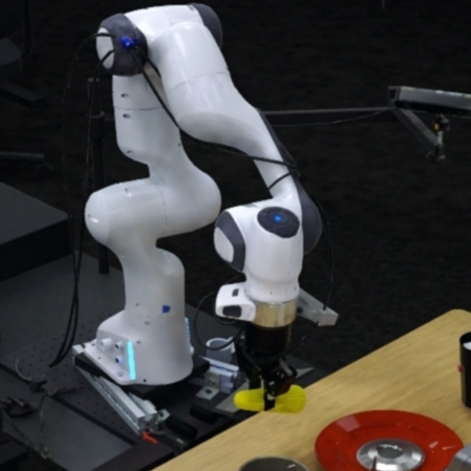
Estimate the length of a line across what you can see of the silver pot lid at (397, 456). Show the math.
Real size ≈ 11.6 cm
Edges: (356, 456), (424, 456)
Apparent size = 424 - 356 = 68 px
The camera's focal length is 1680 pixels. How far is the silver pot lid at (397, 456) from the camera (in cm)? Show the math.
Distance = focal length × real size / apparent size = 1680 × 11.6 / 68 = 286.6 cm
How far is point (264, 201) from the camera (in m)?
2.736
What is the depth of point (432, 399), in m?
3.072
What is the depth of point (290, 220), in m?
2.632
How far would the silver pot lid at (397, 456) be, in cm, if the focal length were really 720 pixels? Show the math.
Distance = focal length × real size / apparent size = 720 × 11.6 / 68 = 122.8 cm
